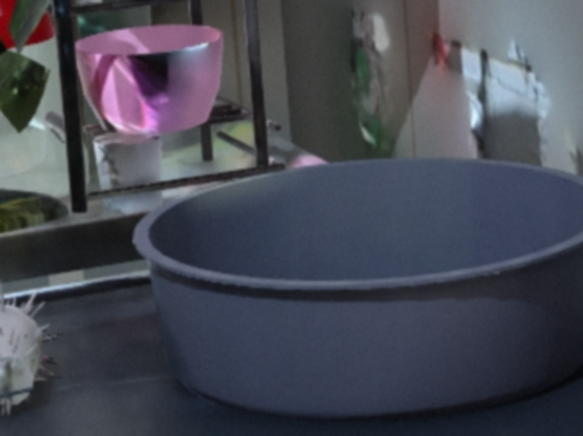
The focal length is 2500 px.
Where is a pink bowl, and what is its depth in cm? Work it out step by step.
Position in the image: (154, 70)
Opposite edges: (82, 84), (221, 74)
Apparent span = sqrt((221 - 82)^2 + (84 - 74)^2) = 139 px
Actual span ≈ 12.4 cm
Distance from the camera = focal length * actual span / apparent span = 2500 * 12.4 / 139 = 223.0 cm
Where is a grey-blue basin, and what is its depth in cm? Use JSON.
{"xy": [459, 327], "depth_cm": 166.6}
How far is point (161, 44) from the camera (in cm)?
229.8
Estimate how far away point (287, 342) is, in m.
1.68
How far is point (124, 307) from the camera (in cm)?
200.7
